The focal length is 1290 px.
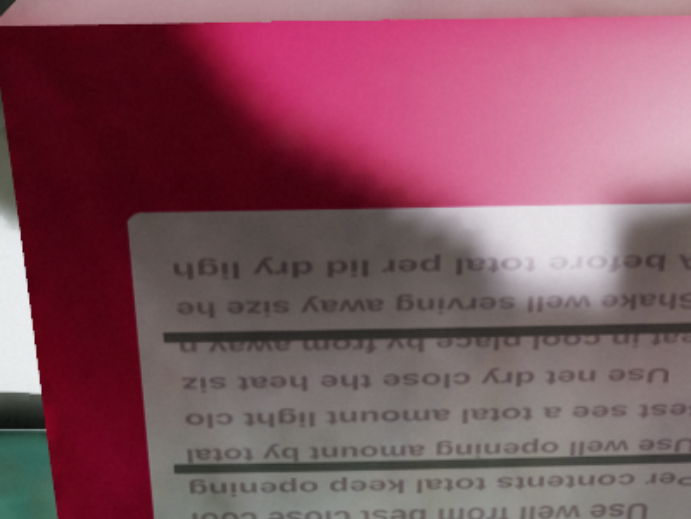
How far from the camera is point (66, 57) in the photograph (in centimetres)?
8.9

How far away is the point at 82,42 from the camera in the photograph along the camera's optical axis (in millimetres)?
88

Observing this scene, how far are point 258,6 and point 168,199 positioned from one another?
1.5 cm

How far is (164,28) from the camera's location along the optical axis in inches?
3.47

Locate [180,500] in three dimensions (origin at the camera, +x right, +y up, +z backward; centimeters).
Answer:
(-1.3, -1.9, -10.5)

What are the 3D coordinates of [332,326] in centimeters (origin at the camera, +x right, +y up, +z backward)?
(-0.1, -0.5, -9.8)

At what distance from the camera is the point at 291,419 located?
3.99 inches

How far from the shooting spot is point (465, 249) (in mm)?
95

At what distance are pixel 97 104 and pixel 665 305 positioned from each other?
44mm

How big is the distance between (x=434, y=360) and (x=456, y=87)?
0.022 m

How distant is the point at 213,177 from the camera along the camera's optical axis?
93 millimetres

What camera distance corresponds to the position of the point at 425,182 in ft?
0.304

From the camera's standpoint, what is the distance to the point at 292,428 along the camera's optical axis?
0.333 ft

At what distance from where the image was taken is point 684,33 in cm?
8.8

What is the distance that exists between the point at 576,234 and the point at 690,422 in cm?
1.9

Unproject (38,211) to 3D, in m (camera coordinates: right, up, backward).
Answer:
(-0.022, 0.003, -0.094)

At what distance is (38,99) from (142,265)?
0.014 m
